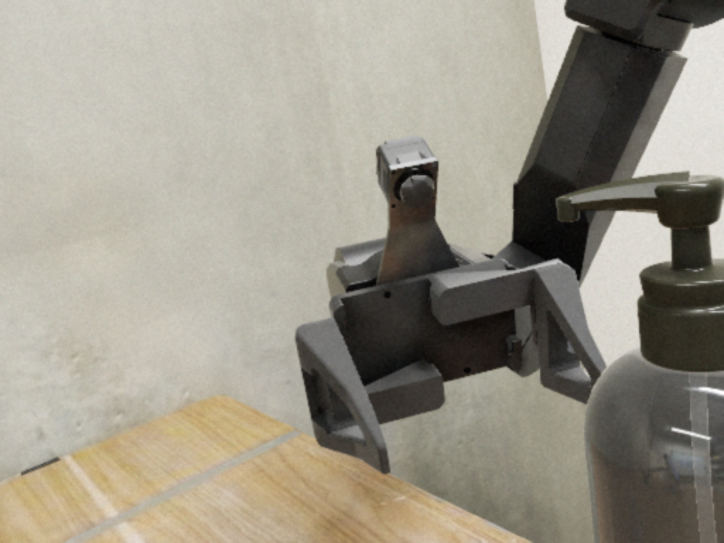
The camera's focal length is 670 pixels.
How far into the scene is the spot at pixel column 670, row 297, counting from the camera (meters)?
0.17 m from the camera.

How far into the scene is the spot at pixel column 437, row 416, counting from the camera (meters)?
1.22 m from the camera.

How far into the scene is the spot at pixel column 458, row 234, counting from the camera (meters)?
1.23 m from the camera.

How far into the scene is the spot at pixel column 515, row 20, counting from the camera (meters)?
1.29 m from the camera.

How far into the scene is the spot at pixel column 183, row 249, counting from the camera (meters)?
0.93 m from the camera.

